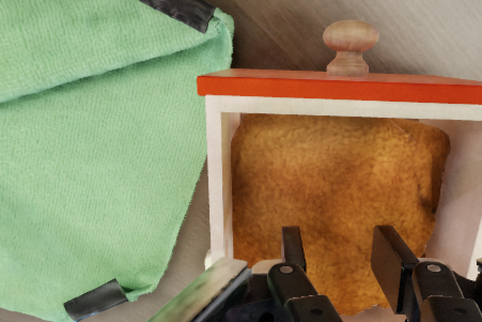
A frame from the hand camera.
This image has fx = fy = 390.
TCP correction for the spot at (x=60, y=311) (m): 0.186 to the left and 0.098 down
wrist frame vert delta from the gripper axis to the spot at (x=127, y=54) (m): 0.079 up
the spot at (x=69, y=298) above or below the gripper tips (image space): below
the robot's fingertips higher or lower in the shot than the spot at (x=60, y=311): higher
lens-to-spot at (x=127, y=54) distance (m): 0.197
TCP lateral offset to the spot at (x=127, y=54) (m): 0.100 to the left
